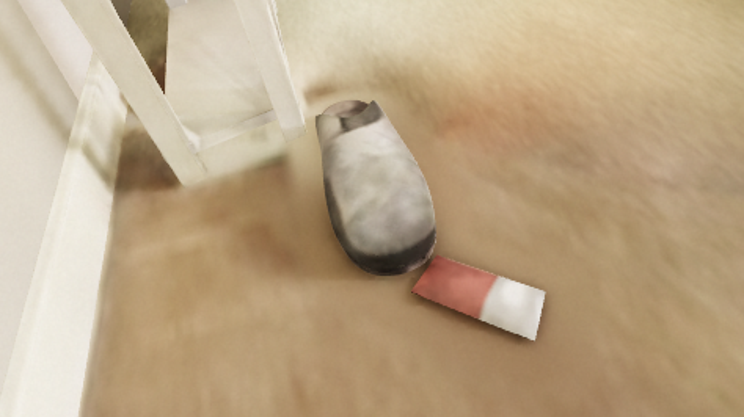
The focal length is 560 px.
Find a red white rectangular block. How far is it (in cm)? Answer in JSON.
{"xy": [492, 304], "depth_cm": 49.6}
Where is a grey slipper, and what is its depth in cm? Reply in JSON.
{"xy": [369, 220], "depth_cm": 54.9}
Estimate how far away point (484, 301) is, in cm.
49.9
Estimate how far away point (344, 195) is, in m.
0.570
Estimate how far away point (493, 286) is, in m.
0.509
